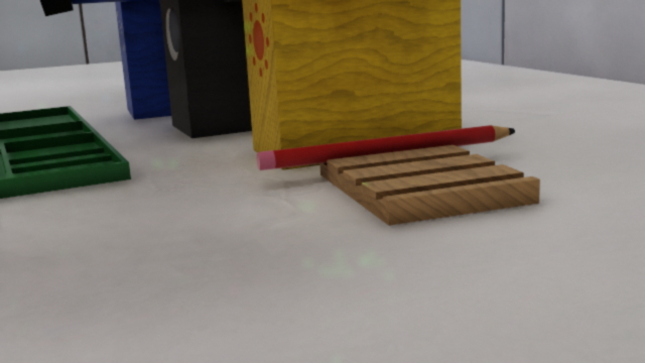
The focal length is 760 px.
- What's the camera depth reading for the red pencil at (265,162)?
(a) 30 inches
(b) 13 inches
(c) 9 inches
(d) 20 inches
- b
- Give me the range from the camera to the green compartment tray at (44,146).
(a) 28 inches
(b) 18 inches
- b
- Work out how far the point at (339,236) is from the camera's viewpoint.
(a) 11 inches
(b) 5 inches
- a
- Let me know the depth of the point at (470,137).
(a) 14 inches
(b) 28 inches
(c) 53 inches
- a
